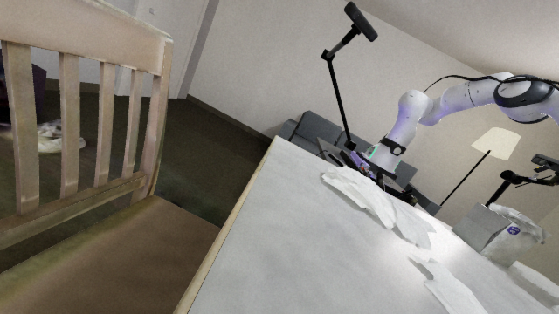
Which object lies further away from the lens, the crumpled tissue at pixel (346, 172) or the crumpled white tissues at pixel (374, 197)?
the crumpled tissue
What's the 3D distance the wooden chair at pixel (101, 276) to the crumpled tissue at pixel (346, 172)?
approx. 58.3 cm
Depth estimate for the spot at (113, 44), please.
approx. 37.9 cm
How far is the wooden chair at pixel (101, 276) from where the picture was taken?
approx. 37.1 cm
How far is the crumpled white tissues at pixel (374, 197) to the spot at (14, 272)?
approx. 68.9 cm
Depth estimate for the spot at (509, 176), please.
approx. 82.8 cm
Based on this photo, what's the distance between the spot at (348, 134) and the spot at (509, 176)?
approx. 69.2 cm
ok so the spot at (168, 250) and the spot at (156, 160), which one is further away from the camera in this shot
the spot at (156, 160)
